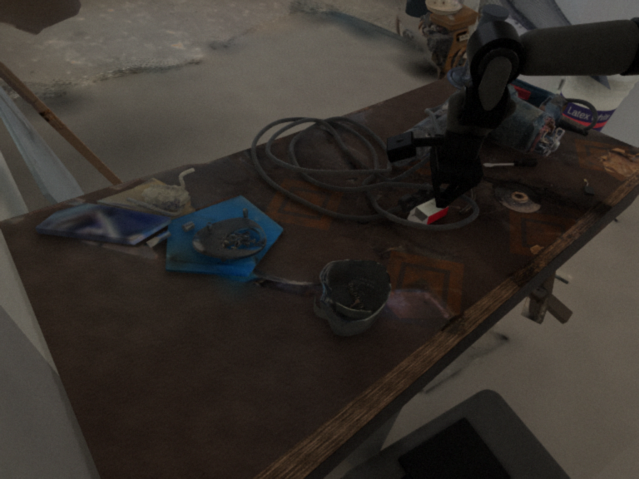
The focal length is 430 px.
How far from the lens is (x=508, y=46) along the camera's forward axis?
0.501 metres

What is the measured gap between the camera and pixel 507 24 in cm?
52.5

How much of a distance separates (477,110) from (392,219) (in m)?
0.216

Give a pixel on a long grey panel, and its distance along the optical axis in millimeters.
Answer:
[37, 163], 1029 millimeters

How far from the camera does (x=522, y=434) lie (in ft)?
3.281

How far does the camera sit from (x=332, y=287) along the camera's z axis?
599 millimetres

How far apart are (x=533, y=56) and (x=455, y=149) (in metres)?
0.152

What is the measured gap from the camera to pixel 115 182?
5.411ft

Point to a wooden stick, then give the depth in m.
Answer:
[18, 86], 1.241 m

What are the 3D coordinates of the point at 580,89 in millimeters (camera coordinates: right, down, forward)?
(1300, -749, 2128)

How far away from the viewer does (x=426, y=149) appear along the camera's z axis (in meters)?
0.809

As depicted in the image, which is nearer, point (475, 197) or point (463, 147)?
point (463, 147)

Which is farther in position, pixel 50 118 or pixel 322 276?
pixel 50 118

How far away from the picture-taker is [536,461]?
96.1cm

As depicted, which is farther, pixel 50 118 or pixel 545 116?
pixel 50 118

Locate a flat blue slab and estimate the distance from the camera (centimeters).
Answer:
(114, 227), 65.0 centimeters

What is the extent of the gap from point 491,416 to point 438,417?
0.124 metres

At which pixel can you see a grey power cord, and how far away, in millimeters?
(415, 200), 721 millimeters

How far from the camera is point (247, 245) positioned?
2.101ft

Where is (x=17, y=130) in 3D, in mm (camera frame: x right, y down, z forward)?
(-773, -281, 1095)

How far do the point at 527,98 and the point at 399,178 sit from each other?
438 mm
